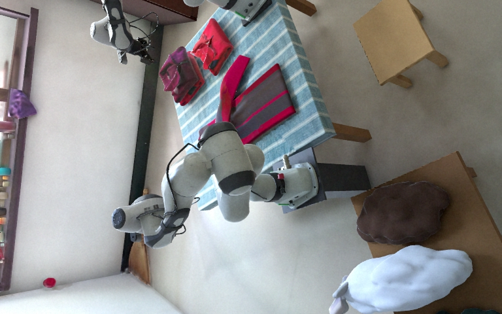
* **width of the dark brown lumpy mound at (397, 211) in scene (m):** 0.31
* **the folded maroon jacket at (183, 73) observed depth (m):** 2.09
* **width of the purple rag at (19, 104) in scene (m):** 0.17
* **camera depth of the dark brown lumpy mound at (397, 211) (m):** 1.40
